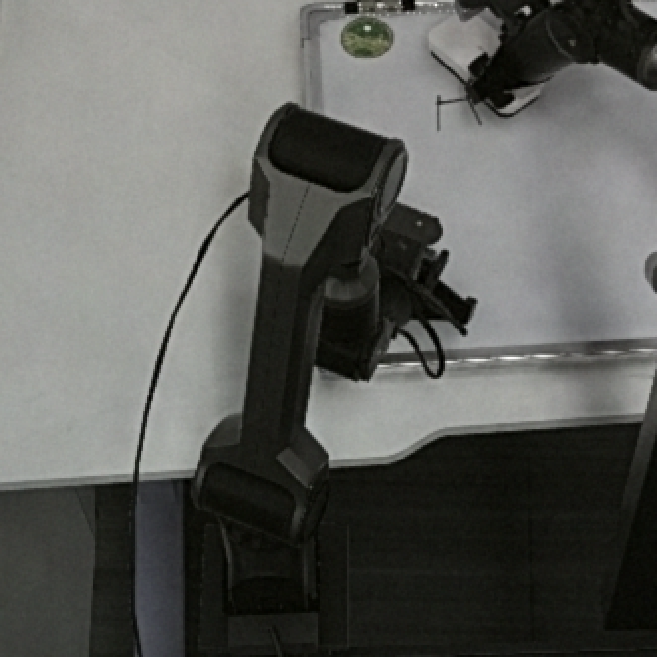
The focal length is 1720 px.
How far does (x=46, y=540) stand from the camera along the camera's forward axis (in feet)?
6.446

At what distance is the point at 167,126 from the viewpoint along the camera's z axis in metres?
1.751

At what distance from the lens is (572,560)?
2296 mm

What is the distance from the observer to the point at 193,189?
1.711 metres

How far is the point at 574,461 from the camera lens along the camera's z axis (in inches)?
93.17

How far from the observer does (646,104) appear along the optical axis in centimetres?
172.7

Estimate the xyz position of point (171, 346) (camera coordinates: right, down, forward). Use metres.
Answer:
(-0.147, 0.016, 1.624)

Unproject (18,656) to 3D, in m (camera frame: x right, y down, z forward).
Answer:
(-0.316, 0.335, 1.799)

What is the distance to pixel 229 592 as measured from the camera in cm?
144.3

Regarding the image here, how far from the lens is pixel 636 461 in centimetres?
126.2

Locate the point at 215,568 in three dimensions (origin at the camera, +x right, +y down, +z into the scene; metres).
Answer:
(-0.096, 0.204, 1.483)

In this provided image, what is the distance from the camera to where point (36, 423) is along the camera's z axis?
1.589 m
